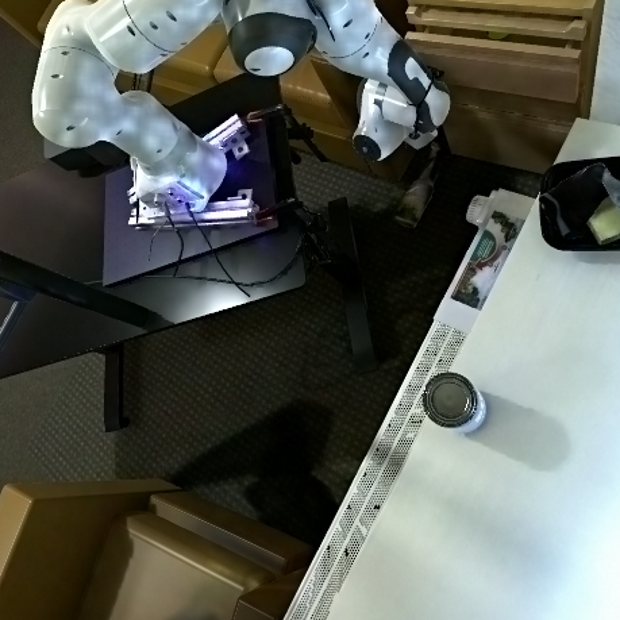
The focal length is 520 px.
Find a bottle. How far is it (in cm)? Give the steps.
Position in the image: (419, 191)
Endpoints: (401, 225), (444, 146)
Apparent size = √((444 − 401)² + (225 − 146)²) = 90 px
Actual size ≈ 31.6 cm
Distance from the camera = focal length × actual size ÷ apparent size = 520 × 31.6 ÷ 90 = 182.6 cm
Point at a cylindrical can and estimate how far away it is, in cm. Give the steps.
Position in the image: (442, 407)
Endpoints: (434, 422), (472, 385)
Apparent size = √((472 − 434)² + (422 − 385)²) = 53 px
Actual size ≈ 7.1 cm
Distance from the camera = focal length × actual size ÷ apparent size = 520 × 7.1 ÷ 53 = 69.7 cm
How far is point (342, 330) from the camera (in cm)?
176.4
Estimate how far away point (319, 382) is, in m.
1.735
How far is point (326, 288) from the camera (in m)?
1.840
